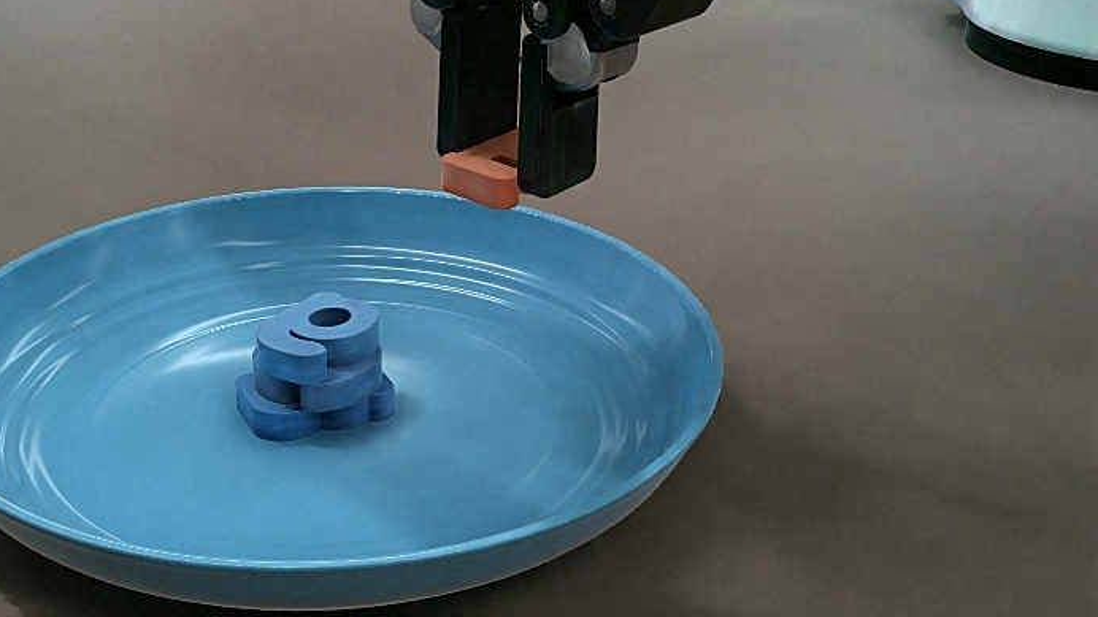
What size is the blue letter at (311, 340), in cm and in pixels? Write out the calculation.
True size: about 3.4 cm
Endpoints: (262, 368), (374, 307)
Size in the image = sqrt((374 - 262)^2 + (368 - 307)^2) = 128 px
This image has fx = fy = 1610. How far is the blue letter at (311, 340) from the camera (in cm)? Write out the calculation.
Depth = focal length * true size / size in the image = 1610 * 3.4 / 128 = 42.8 cm
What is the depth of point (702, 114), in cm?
65.3
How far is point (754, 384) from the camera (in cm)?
44.0
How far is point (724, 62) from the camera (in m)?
0.721
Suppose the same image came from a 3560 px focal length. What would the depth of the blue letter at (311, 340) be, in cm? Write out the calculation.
Depth = focal length * true size / size in the image = 3560 * 3.4 / 128 = 94.6 cm
